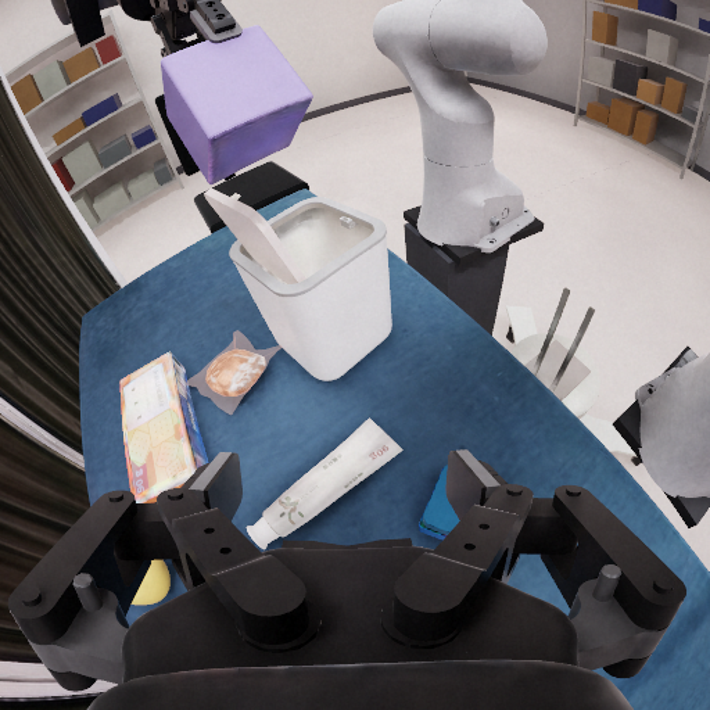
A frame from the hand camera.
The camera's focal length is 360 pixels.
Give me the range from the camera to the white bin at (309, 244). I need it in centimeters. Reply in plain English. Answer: From the viewpoint of this photo, the white bin at (309, 244) is 47 centimeters away.
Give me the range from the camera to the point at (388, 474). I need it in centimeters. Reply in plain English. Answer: From the viewpoint of this photo, the point at (388, 474) is 37 centimeters away.
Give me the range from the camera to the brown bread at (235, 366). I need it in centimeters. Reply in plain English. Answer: From the viewpoint of this photo, the brown bread at (235, 366) is 46 centimeters away.
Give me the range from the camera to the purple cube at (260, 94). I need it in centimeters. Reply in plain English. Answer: From the viewpoint of this photo, the purple cube at (260, 94) is 17 centimeters away.
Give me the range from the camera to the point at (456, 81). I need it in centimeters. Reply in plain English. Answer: From the viewpoint of this photo, the point at (456, 81) is 40 centimeters away.
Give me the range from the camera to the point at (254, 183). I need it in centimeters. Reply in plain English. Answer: From the viewpoint of this photo, the point at (254, 183) is 143 centimeters away.
